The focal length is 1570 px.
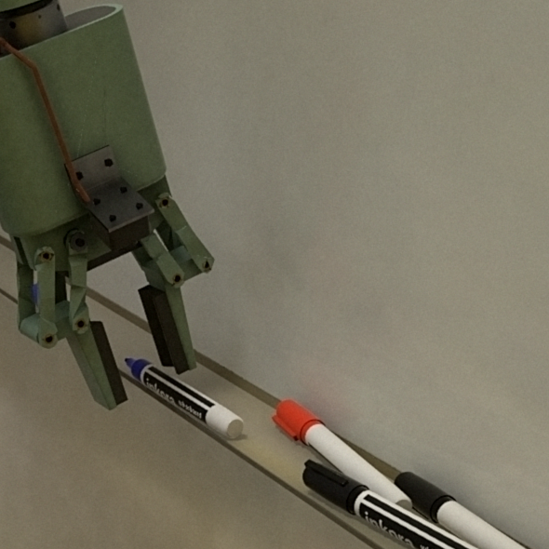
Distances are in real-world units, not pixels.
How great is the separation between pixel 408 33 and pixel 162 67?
254 mm

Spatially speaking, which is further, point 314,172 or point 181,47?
point 181,47

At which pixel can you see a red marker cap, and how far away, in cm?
(294, 425), 83.0 cm

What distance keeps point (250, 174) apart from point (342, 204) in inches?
3.66

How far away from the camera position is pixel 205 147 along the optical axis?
3.046 ft

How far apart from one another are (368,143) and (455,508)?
186 millimetres

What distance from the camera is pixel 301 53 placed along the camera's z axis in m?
0.831

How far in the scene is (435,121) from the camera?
73.8 cm

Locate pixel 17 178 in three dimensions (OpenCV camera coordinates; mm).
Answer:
(-132, -49, 802)

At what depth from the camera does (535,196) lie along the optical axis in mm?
682

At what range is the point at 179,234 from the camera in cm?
86.1

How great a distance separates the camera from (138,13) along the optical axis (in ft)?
3.240

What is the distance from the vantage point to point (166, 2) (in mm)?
955

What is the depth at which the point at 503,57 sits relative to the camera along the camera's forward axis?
2.271 ft

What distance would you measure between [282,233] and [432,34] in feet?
0.557

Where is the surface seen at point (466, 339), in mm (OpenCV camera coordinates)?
(89, 30, 731)

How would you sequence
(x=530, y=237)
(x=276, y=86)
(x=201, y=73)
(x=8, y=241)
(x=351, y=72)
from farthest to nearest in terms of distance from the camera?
(x=8, y=241) > (x=201, y=73) > (x=276, y=86) > (x=351, y=72) > (x=530, y=237)

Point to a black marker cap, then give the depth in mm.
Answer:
(325,476), 751 mm

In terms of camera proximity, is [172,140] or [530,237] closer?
[530,237]
